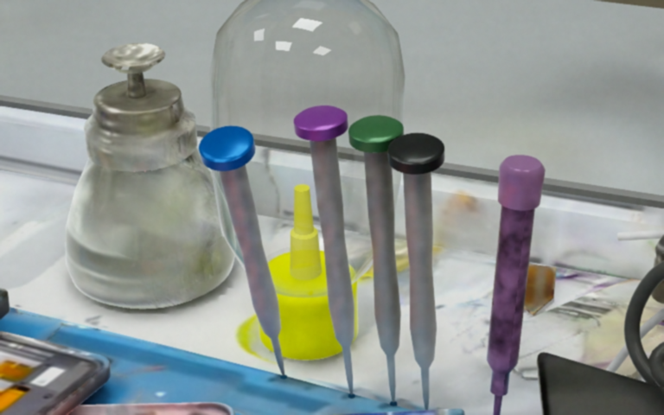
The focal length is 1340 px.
The spot at (178, 187) or the spot at (418, 314), farther from camera?

the spot at (178, 187)

For this image, determine the depth of the spot at (391, 233). I need it in cm.

46.4 cm

quick q: the spot at (294, 312) under 30 cm from the cam? (Y/N)

N

Tell me if the spot at (313, 328) is farther away than the spot at (417, 172). (Y/N)

Y

what is distance of the spot at (469, 278) to the camera
I need it in cm.

58.7 cm

Distance from the spot at (178, 187) to the spot at (469, 278)? I need it in cm.

13.3 cm

what is distance between the spot at (417, 172) and the spot at (313, 328)
I need it in cm.

12.2 cm

